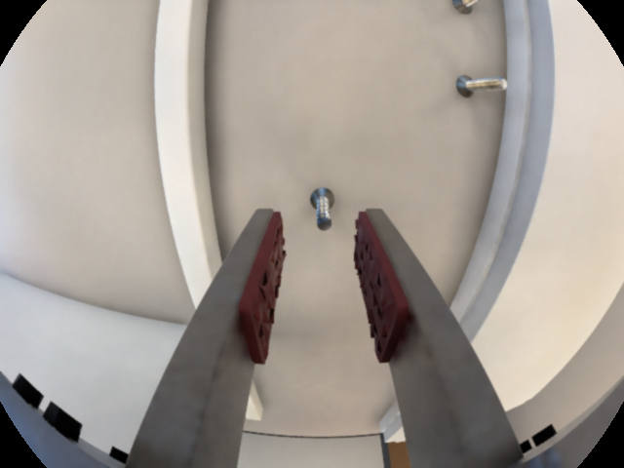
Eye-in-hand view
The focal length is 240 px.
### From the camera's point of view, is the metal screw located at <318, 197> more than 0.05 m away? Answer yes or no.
Yes.

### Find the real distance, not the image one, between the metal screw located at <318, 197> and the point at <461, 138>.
0.069 m.

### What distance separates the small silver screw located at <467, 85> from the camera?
0.072 m.

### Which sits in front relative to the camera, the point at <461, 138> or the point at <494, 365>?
The point at <461, 138>.

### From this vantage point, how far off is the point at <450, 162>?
0.093 m.

